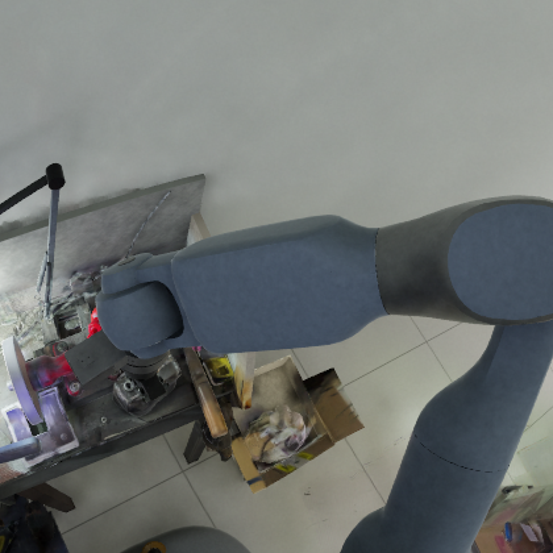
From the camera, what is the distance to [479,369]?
33.8 cm

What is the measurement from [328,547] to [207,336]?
4.672ft

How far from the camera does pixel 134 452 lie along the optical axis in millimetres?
1526

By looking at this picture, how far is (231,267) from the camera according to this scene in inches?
14.85

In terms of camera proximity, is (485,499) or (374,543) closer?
(485,499)

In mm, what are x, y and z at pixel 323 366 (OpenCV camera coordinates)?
(183, 355, 1855)

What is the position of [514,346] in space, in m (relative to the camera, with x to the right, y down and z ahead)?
(0.176, 0.049, 0.321)

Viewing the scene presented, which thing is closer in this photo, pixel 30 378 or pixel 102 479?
pixel 30 378

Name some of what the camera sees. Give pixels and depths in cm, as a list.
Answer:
- carton [296,431]: 148.6 cm
- tool rest plate [62,432]: 69.0 cm

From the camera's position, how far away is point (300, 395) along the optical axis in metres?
1.577

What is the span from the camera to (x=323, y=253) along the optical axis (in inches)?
13.71

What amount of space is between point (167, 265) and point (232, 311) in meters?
0.077

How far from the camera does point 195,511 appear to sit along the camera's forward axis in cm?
146.9

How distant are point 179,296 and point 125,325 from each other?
0.204ft

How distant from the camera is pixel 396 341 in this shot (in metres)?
1.994

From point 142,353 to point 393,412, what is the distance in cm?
155.8

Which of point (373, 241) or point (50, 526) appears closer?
point (373, 241)

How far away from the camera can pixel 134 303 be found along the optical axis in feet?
1.407
